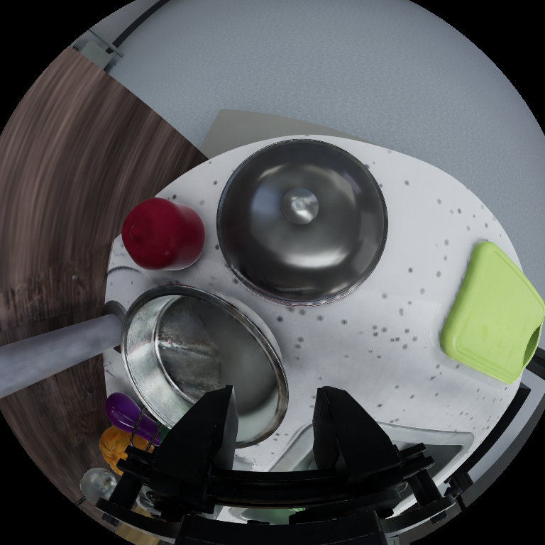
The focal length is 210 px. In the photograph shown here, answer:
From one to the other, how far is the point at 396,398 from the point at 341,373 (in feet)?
0.150

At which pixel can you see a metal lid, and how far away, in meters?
[329,218], 0.091 meters

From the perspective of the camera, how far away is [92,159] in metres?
0.083

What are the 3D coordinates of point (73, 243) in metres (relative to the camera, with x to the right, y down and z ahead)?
(-0.130, -0.019, 0.093)

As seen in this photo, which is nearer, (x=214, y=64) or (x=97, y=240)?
(x=97, y=240)

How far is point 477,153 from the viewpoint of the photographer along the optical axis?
0.487 metres

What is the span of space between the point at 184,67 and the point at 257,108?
0.651m

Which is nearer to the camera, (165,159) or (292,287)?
(292,287)

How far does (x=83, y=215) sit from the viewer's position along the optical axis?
9.4 centimetres

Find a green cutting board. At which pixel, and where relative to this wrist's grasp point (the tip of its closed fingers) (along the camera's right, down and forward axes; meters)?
(479,338), offset (0.126, -0.018, 0.000)

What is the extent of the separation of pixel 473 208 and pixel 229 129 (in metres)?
0.825

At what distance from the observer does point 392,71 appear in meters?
0.521

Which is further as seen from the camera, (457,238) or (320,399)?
(457,238)

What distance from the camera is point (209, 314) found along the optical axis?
0.115 m

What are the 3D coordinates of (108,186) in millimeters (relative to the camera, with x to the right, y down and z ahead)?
(-113, -59, 106)

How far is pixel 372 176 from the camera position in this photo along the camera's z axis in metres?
0.097

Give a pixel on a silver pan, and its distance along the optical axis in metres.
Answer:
(223, 336), 0.115 metres

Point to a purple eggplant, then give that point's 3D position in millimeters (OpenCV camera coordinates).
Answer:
(115,403), at (-129, 108, 114)

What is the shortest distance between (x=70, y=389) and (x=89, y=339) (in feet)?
0.258

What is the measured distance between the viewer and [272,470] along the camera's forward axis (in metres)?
0.117

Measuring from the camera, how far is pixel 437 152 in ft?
1.754
